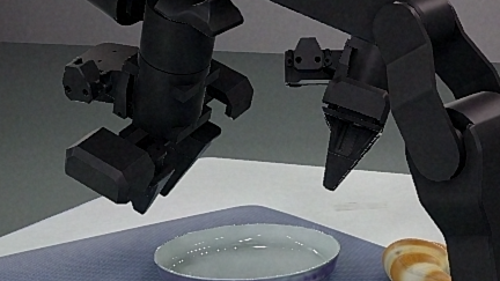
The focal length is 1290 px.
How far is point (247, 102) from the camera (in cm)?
109.6
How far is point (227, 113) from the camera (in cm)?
108.1
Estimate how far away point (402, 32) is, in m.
0.833
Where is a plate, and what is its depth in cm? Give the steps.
Location: (234, 273)
Edge pixels: (155, 261), (336, 261)
Size in the image = 336 - 155 = 181 px
Actual size ~ 18.3 cm
Depth = focal length * actual size / size in the image = 1290 * 18.3 / 181 = 130.4 cm
